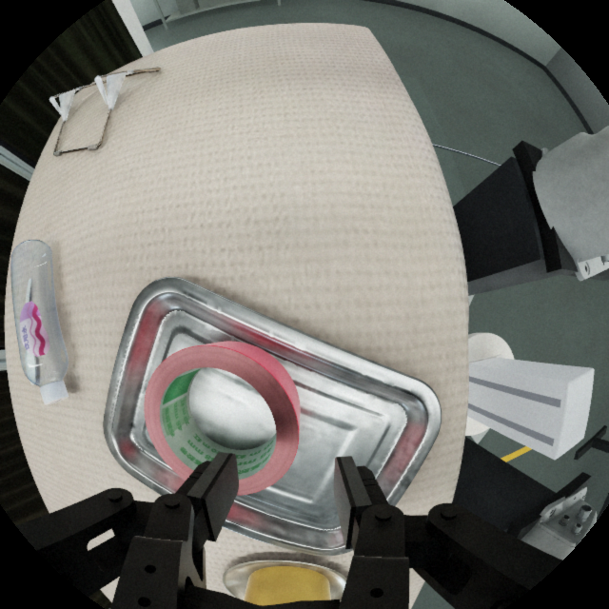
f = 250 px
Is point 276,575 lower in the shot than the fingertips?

Yes.

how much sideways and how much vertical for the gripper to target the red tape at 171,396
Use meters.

0.081 m to the left and 0.017 m up, roughly.

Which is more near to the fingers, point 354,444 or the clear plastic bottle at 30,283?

Pretty sure it's point 354,444.

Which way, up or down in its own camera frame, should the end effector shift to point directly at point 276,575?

Move down in the image.

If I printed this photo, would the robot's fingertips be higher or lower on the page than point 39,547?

In the photo, the robot's fingertips appear higher than point 39,547.

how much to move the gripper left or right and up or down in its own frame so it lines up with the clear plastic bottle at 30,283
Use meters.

The in-plane displacement from the gripper axis to the clear plastic bottle at 30,283 amounts to 0.264 m to the left and 0.100 m up.

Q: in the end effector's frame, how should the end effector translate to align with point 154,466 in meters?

Move the gripper 0.126 m to the left and 0.065 m down.

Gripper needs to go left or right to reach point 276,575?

I'm going with left.

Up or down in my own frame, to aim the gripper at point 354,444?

In the gripper's own frame, pointing straight at point 354,444 requires the gripper to move down.

